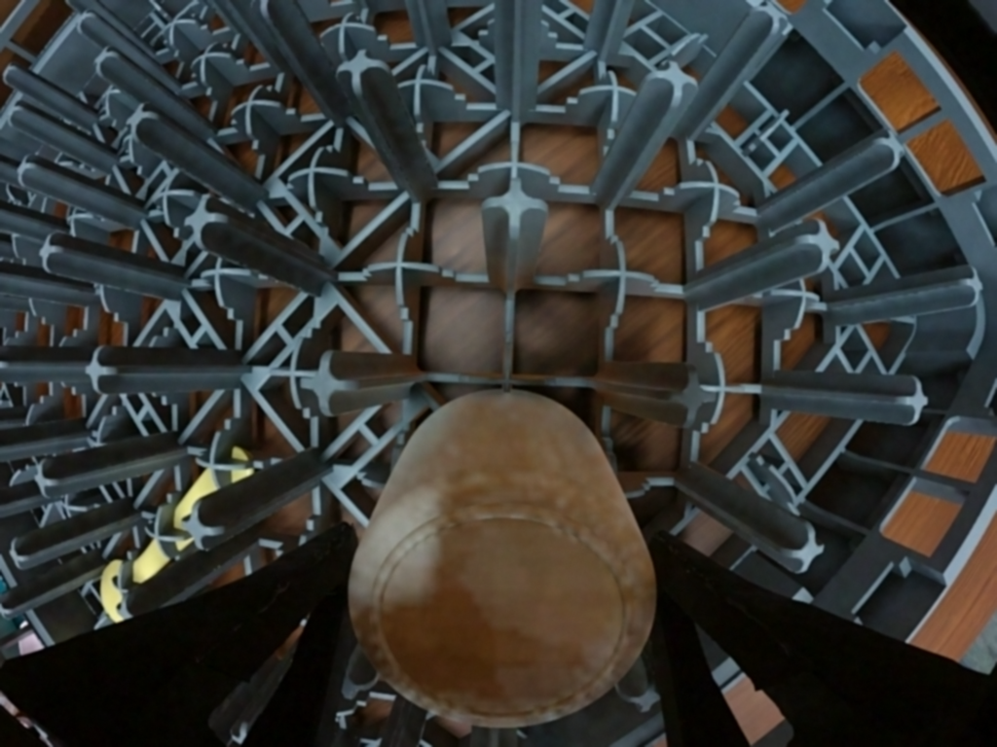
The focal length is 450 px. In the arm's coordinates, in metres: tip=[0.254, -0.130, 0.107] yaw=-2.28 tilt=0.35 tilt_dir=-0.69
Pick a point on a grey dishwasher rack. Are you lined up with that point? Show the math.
Grey dishwasher rack: at (808, 50)
Spot straight below the gripper: (503, 482)
Offset right in the picture ~ 0.126 m
Offset up in the picture ~ 0.183 m
Picture right, in the arm's axes = (cos(yaw), sin(yaw)) = (cos(-2.28), sin(-2.28)) = (-0.651, -0.759)
Picture up, in the arm's axes = (-sin(yaw), cos(yaw)) = (0.759, -0.651)
Move = offset right * picture right + offset up * picture up = 0.126 * (-0.651, -0.759) + 0.183 * (0.759, -0.651) = (0.057, -0.215) m
New position = tip + move = (0.254, -0.130) + (0.057, -0.215) = (0.311, -0.345) m
Distance to move = sqrt(0.057**2 + (-0.215)**2) = 0.222 m
Lined up (within 0.02 m)? 0.222 >= 0.02, so no
